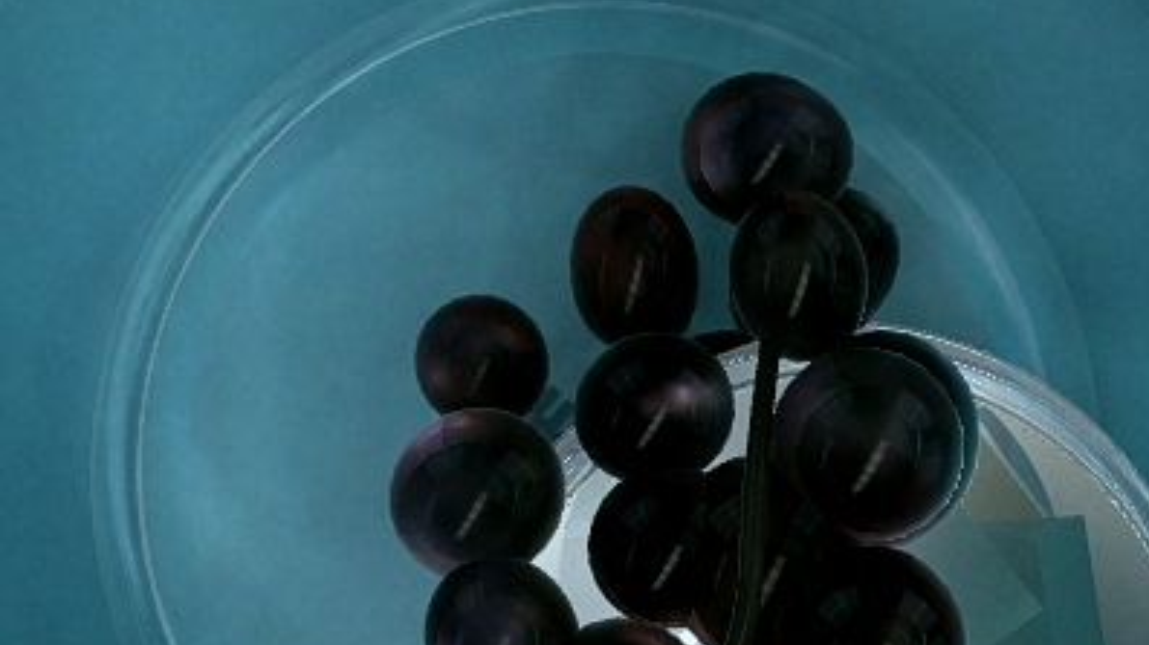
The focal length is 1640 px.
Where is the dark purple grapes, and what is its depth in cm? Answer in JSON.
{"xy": [823, 533], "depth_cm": 17.2}
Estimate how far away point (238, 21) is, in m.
0.233
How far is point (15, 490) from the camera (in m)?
0.235
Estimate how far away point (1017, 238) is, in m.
0.256
